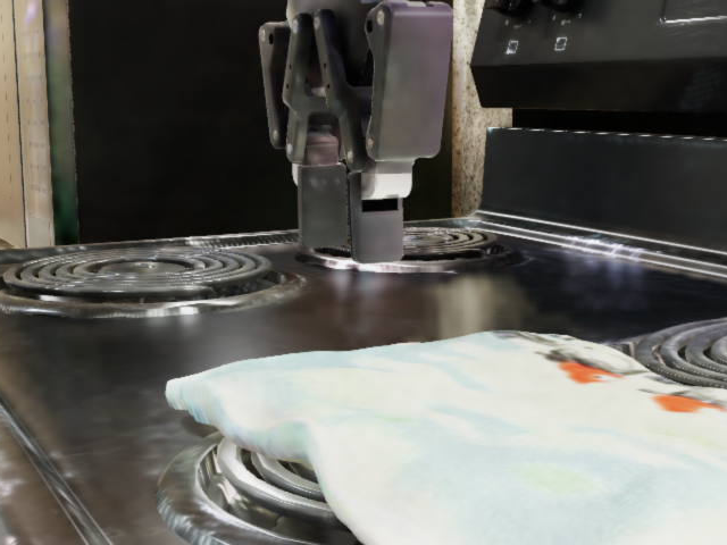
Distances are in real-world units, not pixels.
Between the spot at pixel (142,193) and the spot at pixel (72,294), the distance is 42.4 centimeters.
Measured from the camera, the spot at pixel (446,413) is 39.0 centimeters away.
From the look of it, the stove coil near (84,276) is 75.3 centimeters from the camera.
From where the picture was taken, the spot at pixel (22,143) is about 117.8 centimeters away.
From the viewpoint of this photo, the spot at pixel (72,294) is 71.0 centimeters away.
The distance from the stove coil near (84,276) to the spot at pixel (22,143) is 47.9 centimeters.
